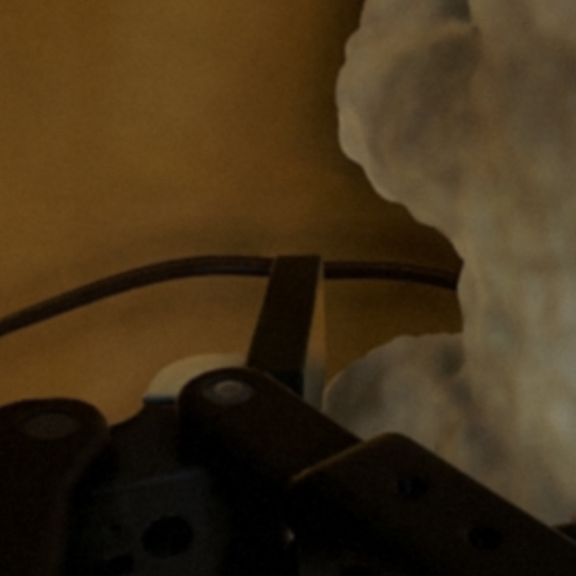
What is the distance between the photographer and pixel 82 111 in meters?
0.198

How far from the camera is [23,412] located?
0.112 meters

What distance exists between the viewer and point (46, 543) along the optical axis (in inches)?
3.64

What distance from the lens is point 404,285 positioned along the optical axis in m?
0.206

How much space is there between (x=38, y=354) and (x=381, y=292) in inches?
2.95

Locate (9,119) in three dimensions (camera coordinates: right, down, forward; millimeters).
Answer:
(-53, -32, 201)

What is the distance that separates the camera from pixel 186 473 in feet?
0.362

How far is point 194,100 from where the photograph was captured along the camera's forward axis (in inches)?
7.64

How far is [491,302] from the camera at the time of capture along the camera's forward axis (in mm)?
138

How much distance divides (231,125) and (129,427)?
9.1cm

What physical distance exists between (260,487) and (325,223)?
0.349 ft

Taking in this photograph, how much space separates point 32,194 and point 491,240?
10.6cm

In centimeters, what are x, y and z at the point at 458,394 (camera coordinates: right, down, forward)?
(2.5, 1.6, 15.1)

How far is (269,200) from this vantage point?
0.660 feet

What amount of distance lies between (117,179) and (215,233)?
0.070 feet

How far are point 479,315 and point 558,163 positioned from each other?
0.096 feet

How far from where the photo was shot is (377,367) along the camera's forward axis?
16.5cm

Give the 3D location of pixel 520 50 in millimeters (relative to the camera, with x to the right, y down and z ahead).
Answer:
(28, -29, 123)
